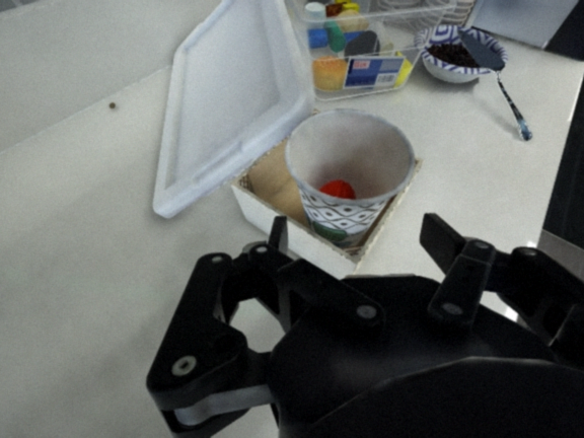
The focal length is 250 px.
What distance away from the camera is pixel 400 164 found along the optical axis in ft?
0.571

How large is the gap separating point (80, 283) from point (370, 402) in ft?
1.012

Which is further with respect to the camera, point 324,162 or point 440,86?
point 440,86

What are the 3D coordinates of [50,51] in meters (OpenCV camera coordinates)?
(-0.287, -0.204, 0.341)

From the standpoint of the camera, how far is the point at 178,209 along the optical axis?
27.0cm

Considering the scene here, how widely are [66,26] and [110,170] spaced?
0.598 feet

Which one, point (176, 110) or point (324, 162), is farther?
point (176, 110)

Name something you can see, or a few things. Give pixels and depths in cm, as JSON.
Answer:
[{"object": "white paper cup", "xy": [369, 170], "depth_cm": 21.8}, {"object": "white bin lid", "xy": [238, 112], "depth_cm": 25.2}, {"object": "metal cake server", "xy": [493, 60], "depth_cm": 34.7}]

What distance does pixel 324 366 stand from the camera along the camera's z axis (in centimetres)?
6.4

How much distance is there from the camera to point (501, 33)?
1.483 feet

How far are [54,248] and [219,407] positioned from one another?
306 mm

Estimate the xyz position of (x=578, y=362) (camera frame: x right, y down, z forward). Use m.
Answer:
(0.084, 0.042, 0.063)

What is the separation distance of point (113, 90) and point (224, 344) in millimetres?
473

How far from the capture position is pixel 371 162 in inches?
8.31

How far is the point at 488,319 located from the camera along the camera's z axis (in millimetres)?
72

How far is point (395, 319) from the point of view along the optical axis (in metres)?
0.075

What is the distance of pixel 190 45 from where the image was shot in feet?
1.373

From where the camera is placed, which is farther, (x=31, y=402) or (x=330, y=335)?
(x=31, y=402)
